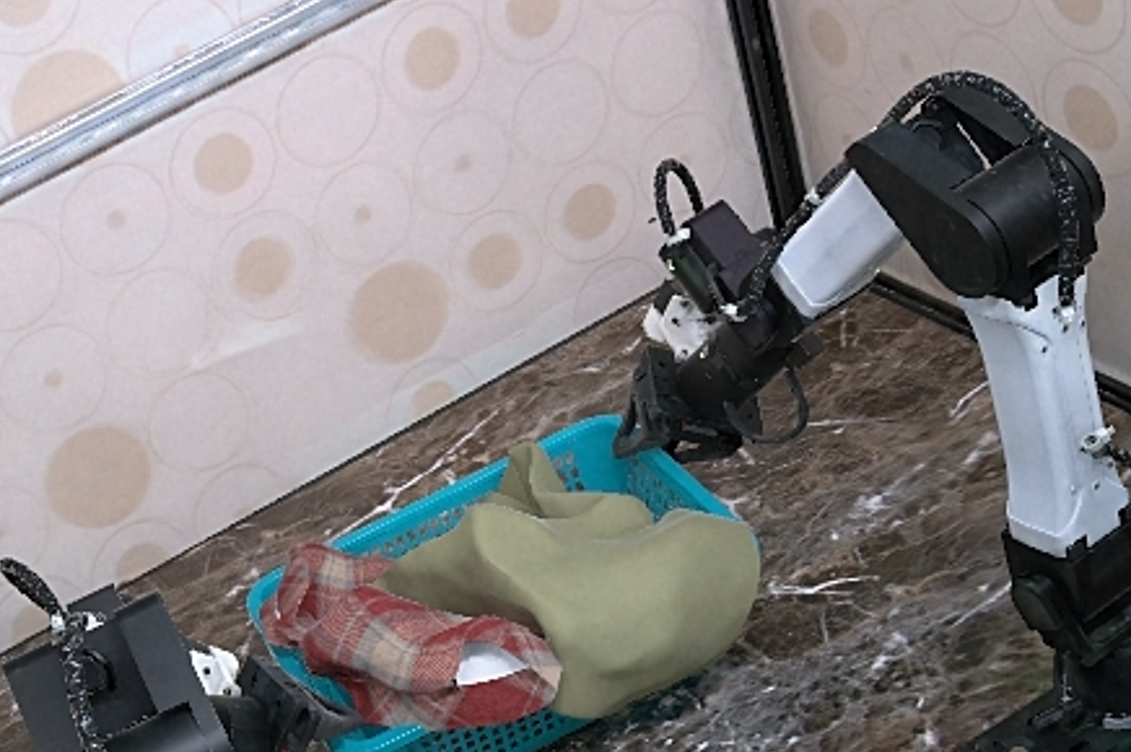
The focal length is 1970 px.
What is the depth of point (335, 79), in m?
1.796
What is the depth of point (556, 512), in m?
1.526
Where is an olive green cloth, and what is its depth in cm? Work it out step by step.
Pixel: (613, 571)
Endpoints: (480, 503), (715, 663)
Apparent size = √((715 − 480)² + (663 − 503)²) = 284 px
True size ≈ 20.5 cm
Depth = focal length × true size / apparent size = 1970 × 20.5 / 284 = 142.2 cm
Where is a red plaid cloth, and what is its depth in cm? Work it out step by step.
Pixel: (431, 688)
Endpoints: (373, 722), (428, 606)
Apparent size = √((428 − 373)² + (722 − 606)²) = 128 px
True size ≈ 9.2 cm
Depth = focal length × true size / apparent size = 1970 × 9.2 / 128 = 141.6 cm
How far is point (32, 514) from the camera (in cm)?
184.1
